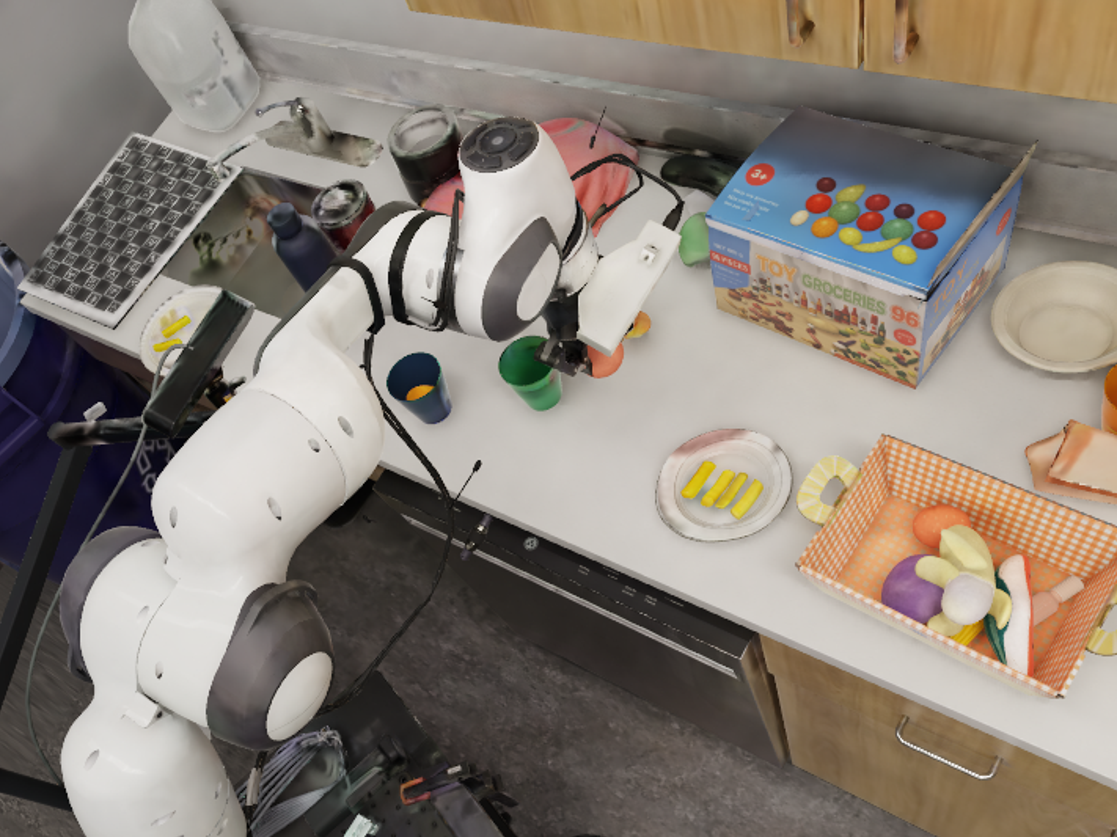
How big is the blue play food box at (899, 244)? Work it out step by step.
Actual size: about 34.8 cm
Opposite edges: (718, 197), (1002, 271)
Size in the image = sqrt((1002 - 718)^2 + (271 - 197)^2) = 293 px
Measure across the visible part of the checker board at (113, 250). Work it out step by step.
Actual size: about 38.1 cm
Opposite edges: (70, 310), (188, 149)
Size in the image = sqrt((188 - 70)^2 + (310 - 149)^2) = 200 px
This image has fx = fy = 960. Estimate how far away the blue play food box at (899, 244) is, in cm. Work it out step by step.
Distance = focal length * actual size / size in the image = 960 * 34.8 / 293 = 114.0 cm
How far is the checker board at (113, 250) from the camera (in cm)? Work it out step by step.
Distance = focal length * actual size / size in the image = 960 * 38.1 / 200 = 182.9 cm
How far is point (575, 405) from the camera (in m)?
1.296
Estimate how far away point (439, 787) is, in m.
1.243
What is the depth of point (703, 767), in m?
1.902
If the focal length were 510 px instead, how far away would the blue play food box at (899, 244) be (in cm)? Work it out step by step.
Distance = focal length * actual size / size in the image = 510 * 34.8 / 293 = 60.6 cm
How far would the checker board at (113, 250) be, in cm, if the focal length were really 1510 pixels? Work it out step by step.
Distance = focal length * actual size / size in the image = 1510 * 38.1 / 200 = 287.7 cm
